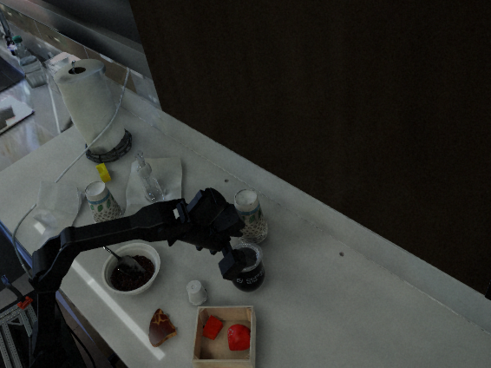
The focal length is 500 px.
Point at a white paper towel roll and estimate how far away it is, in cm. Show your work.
Location: (86, 115)
Edge pixels: (67, 109), (110, 91)
Size in pixels = √((110 - 67)² + (109 - 91)²) = 47 px
Physical size ≈ 14.7 cm
Distance = focal length · physical size / size in pixels = 500 · 14.7 / 47 = 156.4 cm
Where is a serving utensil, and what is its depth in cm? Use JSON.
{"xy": [134, 270], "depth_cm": 132.2}
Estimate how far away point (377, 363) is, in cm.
107.4
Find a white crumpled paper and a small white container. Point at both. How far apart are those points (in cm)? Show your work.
White crumpled paper: pixel (53, 206), depth ≈ 151.5 cm
Small white container: pixel (201, 297), depth ≈ 123.4 cm
Gap across the image ≈ 50.4 cm
Depth gap = 151.5 - 123.4 = 28.1 cm
Total distance = √(gap across the image² + depth gap²) = √(50.4² + 28.1²) = 57.7 cm
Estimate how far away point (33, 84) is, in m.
2.123
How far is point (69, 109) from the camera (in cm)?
156.1
